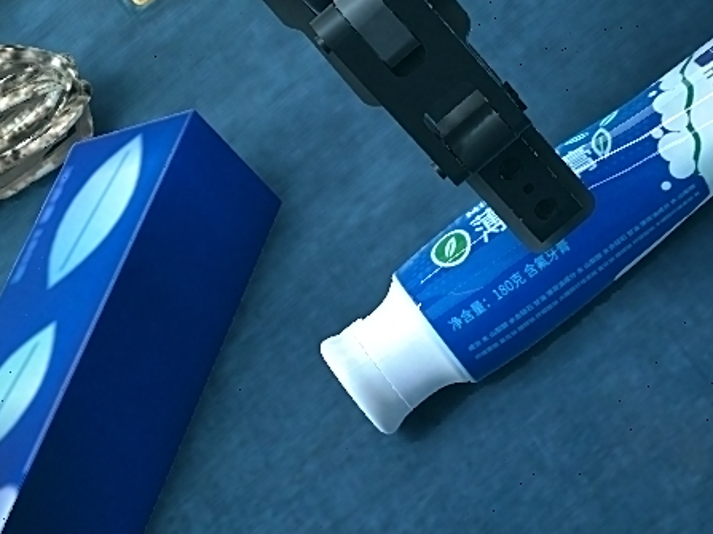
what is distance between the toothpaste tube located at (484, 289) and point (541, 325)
0.8 inches
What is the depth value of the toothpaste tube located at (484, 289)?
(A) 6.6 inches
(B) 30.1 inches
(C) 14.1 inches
B
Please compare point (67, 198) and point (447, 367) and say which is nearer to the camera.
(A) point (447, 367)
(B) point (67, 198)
A
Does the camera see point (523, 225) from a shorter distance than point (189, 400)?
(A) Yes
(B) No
A
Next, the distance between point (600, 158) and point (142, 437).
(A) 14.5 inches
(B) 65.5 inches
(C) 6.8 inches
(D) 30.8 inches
C
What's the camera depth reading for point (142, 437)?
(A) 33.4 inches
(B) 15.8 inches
A
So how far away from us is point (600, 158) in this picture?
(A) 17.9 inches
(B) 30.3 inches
B
